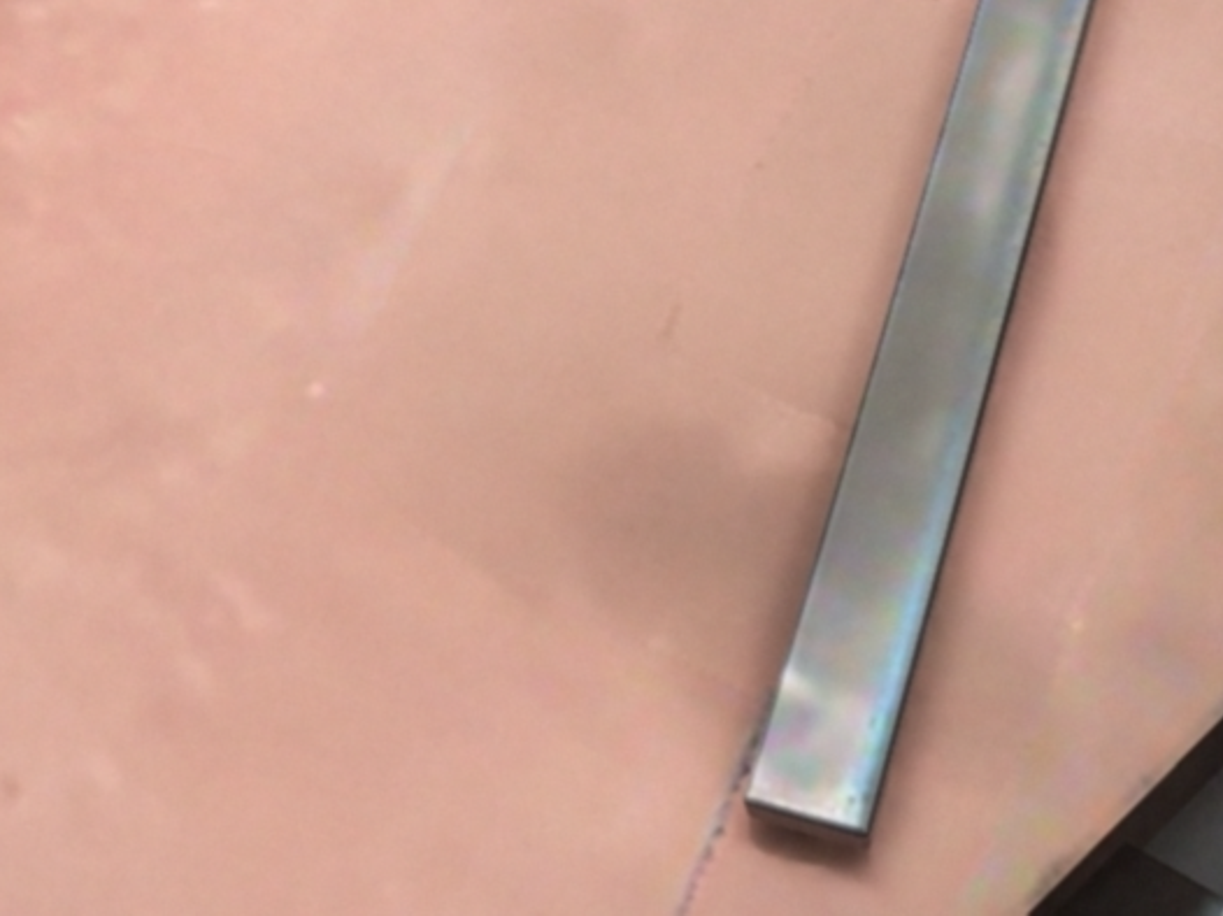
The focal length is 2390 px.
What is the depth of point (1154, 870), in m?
0.366
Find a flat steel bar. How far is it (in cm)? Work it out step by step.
Position in the image: (977, 231)
Edges: (925, 183), (1041, 215)
Apparent size = √((1041 − 925)² + (215 − 183)²) = 120 px
True size ≈ 2.0 cm
Depth = focal length × true size ÷ apparent size = 2390 × 2.0 ÷ 120 = 39.8 cm
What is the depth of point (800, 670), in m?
0.366
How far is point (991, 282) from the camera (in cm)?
39.4
